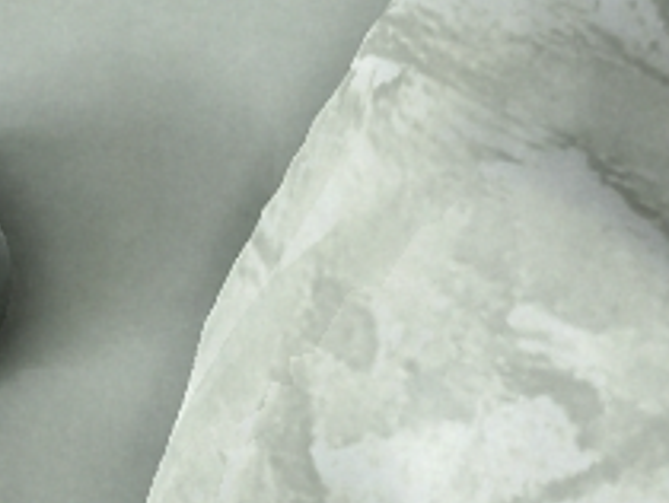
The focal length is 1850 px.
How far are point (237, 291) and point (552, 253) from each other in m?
0.073

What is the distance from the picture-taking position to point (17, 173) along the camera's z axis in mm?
341

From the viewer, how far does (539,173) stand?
0.264 metres

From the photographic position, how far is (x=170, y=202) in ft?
1.112

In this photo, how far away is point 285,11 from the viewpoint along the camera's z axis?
0.352 metres

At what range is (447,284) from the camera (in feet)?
0.861

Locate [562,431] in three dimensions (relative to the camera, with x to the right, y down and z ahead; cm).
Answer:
(3.1, 2.4, 24.9)

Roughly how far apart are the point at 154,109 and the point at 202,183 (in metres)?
0.017

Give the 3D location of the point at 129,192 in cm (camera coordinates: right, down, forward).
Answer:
(-3.7, -1.1, 34.0)

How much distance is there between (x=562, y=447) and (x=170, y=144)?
4.78 inches

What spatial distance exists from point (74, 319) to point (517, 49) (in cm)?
9.6

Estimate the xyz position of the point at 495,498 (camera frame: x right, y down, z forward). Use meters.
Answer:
(0.022, 0.034, 0.252)

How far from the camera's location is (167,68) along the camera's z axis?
34.8 centimetres

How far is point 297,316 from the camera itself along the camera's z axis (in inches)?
10.86

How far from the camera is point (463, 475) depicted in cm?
25.7

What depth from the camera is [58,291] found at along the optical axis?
33.3cm
